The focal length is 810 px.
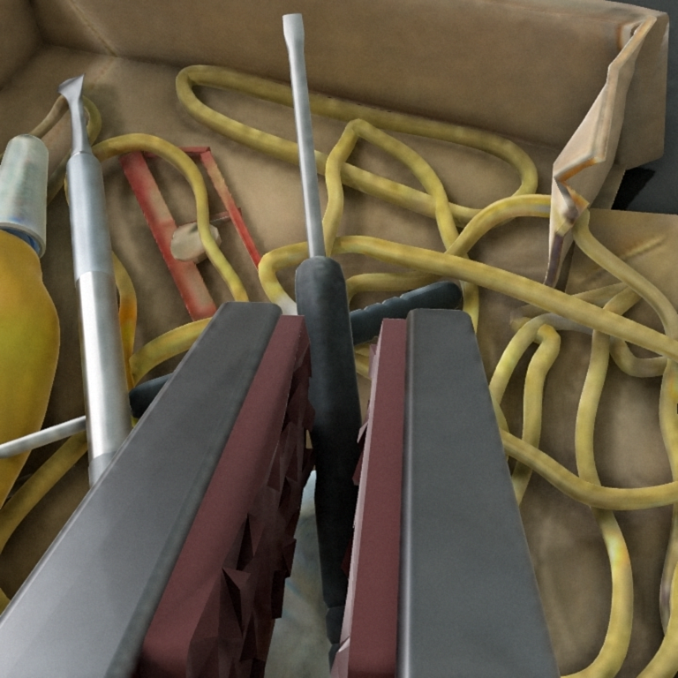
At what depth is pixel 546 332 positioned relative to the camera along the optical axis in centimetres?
12.0

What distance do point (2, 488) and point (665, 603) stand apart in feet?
0.27

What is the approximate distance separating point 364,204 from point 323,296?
6.5 centimetres

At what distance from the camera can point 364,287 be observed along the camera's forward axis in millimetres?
128

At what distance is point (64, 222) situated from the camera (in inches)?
5.56

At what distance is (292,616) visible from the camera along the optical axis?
8.9 cm

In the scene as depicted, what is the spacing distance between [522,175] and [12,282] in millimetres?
84

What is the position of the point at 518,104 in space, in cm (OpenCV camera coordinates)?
(3.1, -4.0, 13.9)

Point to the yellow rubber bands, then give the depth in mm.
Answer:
[180,165], 141 mm

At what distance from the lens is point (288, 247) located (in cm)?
12.8

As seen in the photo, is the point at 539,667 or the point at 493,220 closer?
the point at 539,667

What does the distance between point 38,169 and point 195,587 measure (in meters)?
0.11

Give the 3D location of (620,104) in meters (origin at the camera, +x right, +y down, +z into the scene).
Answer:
(0.044, -0.037, 0.128)

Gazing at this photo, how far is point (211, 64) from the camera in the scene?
0.16 m

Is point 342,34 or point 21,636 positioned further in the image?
point 342,34

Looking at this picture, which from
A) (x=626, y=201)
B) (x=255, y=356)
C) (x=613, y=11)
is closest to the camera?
(x=255, y=356)

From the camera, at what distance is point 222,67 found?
0.515 ft

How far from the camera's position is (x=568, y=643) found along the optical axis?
0.10 m
